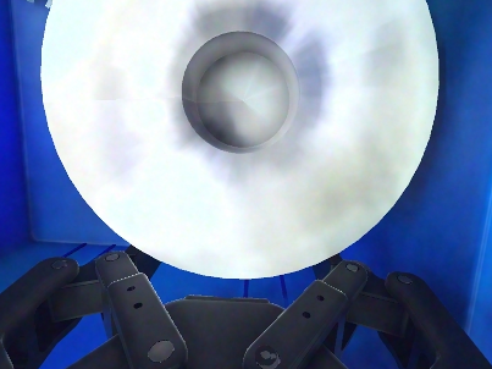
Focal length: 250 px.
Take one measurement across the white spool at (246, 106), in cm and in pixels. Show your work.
Real span ≈ 16.3 cm
Edges: (43, 106), (435, 106)
Span in the image = 435 - 43 = 392 px
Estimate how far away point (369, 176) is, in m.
0.109
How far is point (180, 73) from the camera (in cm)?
10.3
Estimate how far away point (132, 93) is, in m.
0.104
